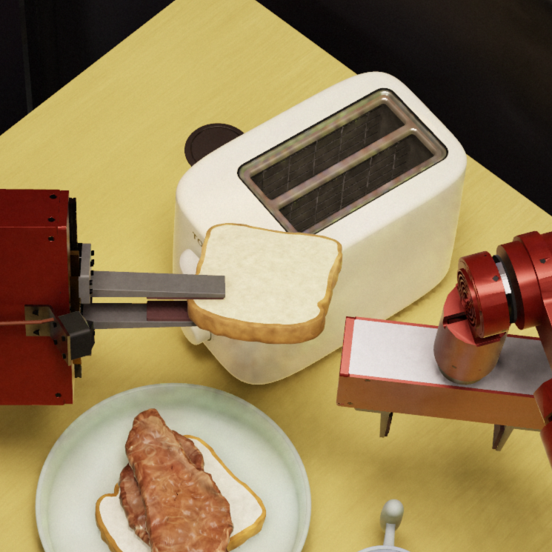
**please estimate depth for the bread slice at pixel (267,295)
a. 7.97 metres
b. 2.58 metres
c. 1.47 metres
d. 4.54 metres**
c

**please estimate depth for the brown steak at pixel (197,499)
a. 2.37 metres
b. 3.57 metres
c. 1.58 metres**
c

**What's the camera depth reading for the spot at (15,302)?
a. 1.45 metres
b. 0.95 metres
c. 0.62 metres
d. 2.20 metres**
a

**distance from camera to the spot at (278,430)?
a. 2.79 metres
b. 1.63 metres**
b

